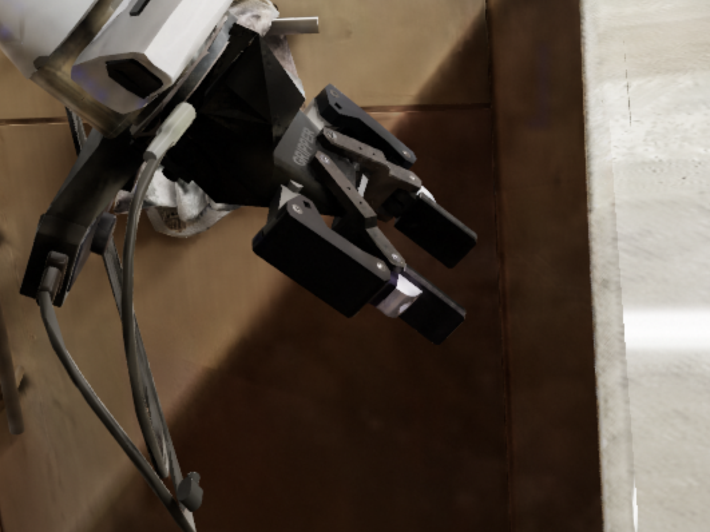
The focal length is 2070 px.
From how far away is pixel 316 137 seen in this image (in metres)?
0.973

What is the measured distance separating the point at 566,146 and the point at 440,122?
0.301ft

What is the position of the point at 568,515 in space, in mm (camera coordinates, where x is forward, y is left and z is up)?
(1641, -170, -198)

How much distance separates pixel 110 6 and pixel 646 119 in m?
0.308

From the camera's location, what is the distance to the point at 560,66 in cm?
144.8

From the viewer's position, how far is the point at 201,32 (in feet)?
2.850

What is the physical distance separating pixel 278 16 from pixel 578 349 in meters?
0.352

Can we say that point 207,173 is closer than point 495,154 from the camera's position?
Yes

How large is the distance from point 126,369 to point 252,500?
15.3 centimetres

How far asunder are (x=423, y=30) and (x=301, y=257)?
1.816 feet

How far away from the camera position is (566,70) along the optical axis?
4.754ft

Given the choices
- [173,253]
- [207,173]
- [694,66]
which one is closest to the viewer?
[207,173]

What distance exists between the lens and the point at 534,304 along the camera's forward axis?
1546 mm

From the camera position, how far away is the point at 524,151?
1483 millimetres

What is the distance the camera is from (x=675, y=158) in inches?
40.41

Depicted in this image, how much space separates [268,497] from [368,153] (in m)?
0.711

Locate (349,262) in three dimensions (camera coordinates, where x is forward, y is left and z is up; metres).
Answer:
(0.914, 0.002, 0.001)

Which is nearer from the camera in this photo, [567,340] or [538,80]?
[538,80]

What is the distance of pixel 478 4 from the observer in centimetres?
142.7

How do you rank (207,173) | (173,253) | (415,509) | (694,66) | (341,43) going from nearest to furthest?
(207,173) → (694,66) → (341,43) → (173,253) → (415,509)

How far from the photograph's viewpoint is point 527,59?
56.97 inches

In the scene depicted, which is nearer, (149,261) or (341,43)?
(341,43)

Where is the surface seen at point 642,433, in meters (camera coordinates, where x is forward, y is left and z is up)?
(0.824, -0.115, -0.067)
